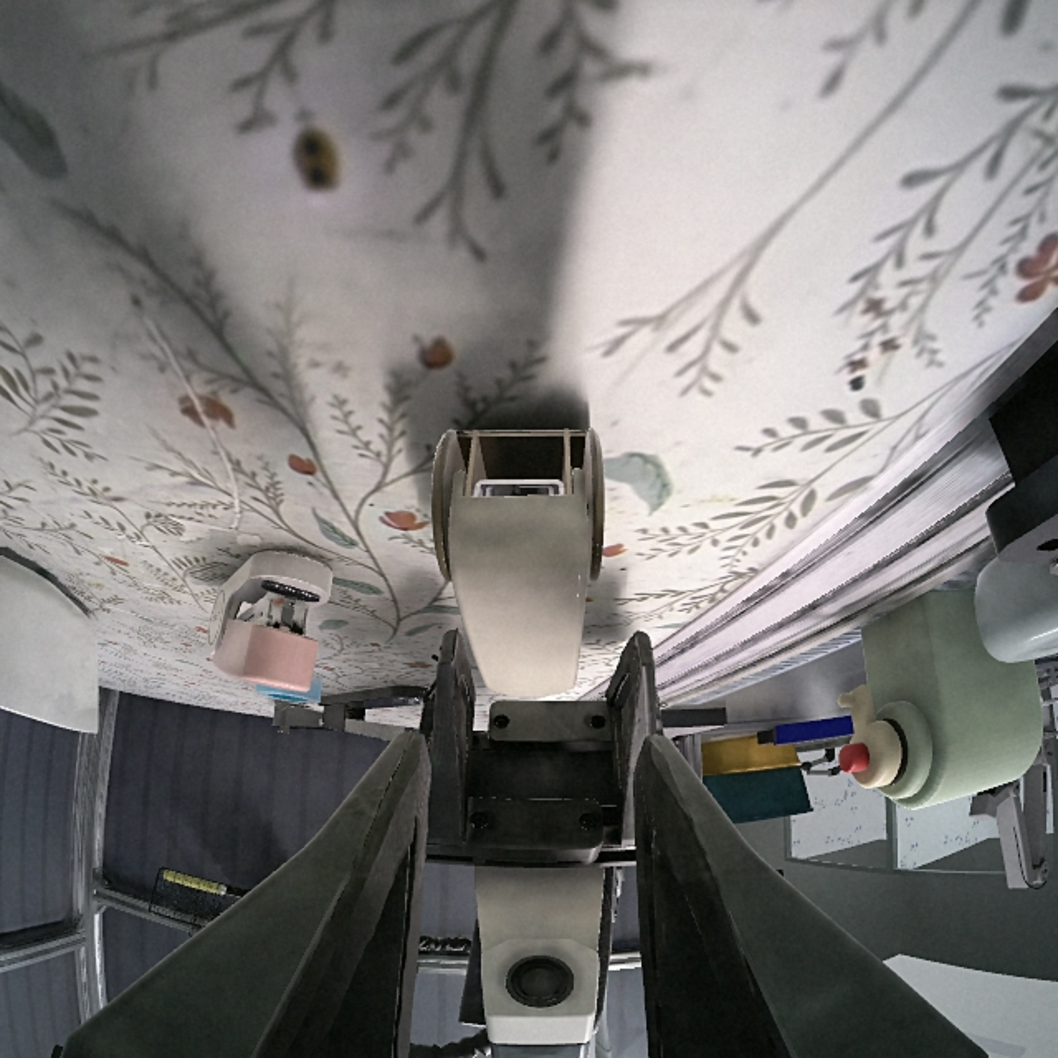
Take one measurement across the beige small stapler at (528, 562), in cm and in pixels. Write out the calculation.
Real span ≈ 2.6 cm
Opposite edges: (438, 562), (601, 562)
Apparent span = 601 - 438 = 163 px
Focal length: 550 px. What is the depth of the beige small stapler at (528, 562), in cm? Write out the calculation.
Distance from the camera = focal length × real span / apparent span = 550 × 2.6 / 163 = 8.8 cm
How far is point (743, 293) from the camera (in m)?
0.07
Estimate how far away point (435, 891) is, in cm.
70.7
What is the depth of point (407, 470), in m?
0.11
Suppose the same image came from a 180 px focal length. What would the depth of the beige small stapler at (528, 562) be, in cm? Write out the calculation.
Distance from the camera = focal length × real span / apparent span = 180 × 2.6 / 163 = 2.9 cm
